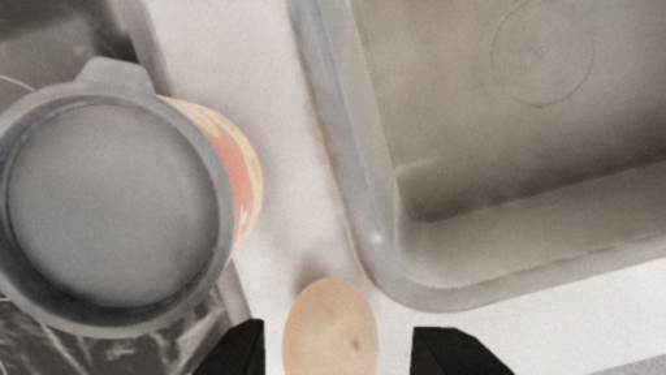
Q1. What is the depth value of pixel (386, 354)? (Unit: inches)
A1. 6.4 inches from the camera.

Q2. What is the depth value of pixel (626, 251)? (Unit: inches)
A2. 5.9 inches from the camera.

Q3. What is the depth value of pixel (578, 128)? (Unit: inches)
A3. 8.4 inches from the camera.

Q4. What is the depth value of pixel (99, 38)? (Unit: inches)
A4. 5.4 inches from the camera.

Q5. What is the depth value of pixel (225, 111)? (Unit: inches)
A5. 5.8 inches from the camera.

